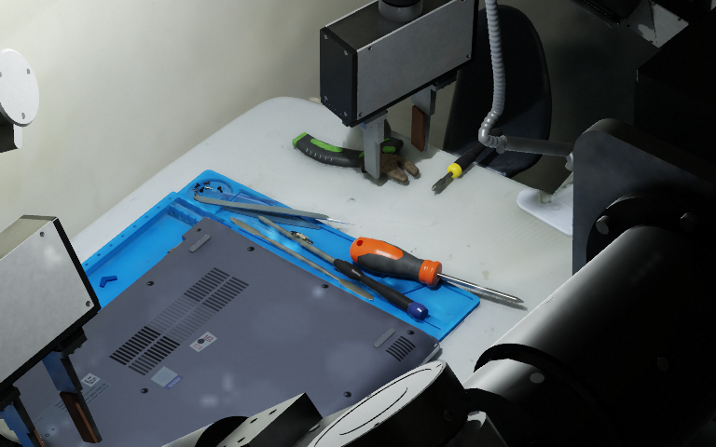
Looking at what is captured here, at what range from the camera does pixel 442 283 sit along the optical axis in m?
1.945

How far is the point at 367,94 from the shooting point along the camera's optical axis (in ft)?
6.347

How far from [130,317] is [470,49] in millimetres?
380

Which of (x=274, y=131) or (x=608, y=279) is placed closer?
(x=608, y=279)

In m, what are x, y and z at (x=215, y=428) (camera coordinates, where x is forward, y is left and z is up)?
(1.353, 0.084, -0.122)

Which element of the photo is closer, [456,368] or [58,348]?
[58,348]

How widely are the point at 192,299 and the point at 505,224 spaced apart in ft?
0.950

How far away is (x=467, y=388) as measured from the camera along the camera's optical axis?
128.5 cm

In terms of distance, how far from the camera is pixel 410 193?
2.045 metres

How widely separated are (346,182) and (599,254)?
712 mm

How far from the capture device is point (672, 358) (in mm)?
1298

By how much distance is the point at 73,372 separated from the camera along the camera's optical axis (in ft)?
5.650

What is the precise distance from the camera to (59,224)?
5.566ft

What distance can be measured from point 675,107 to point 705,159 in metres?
0.037

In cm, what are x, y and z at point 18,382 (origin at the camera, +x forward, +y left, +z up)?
(185.8, 27.7, -13.0)

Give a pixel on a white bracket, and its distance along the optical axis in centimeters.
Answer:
[529,200], 201.3 centimeters

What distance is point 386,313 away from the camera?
1901 millimetres

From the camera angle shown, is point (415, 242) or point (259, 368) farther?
point (415, 242)
